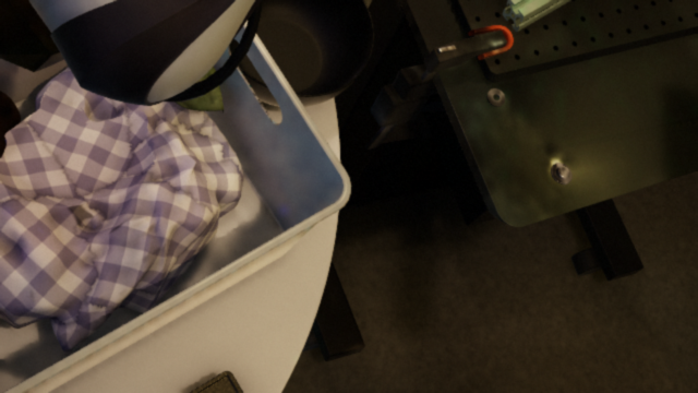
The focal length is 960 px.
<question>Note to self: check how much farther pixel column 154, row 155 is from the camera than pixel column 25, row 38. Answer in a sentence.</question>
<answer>The offset in depth of pixel column 154, row 155 relative to pixel column 25, row 38 is 26.3 cm.</answer>
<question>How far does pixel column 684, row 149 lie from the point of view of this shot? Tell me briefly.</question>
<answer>The depth at pixel column 684, row 149 is 104.0 cm.</answer>
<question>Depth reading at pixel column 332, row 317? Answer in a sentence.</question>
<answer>Along the camera's viewing axis, pixel column 332, row 317 is 164.4 cm out.</answer>
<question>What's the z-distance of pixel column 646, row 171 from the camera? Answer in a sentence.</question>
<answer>From the lens, pixel column 646, row 171 is about 101.5 cm away.</answer>
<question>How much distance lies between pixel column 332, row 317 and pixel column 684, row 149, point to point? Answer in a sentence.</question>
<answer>As the crow flies, pixel column 332, row 317 to pixel column 684, row 149 is 76.4 cm.</answer>
